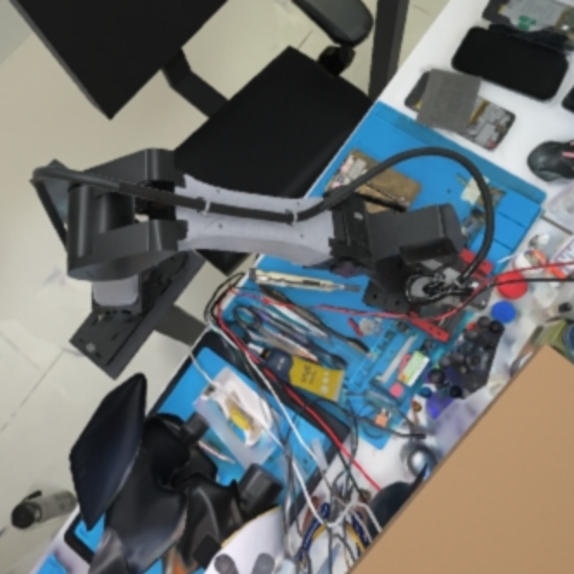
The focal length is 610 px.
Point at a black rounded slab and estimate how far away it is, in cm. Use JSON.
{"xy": [495, 57], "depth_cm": 95.2}
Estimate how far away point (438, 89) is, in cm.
95.5
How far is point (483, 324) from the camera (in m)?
0.743
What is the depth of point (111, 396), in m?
0.669
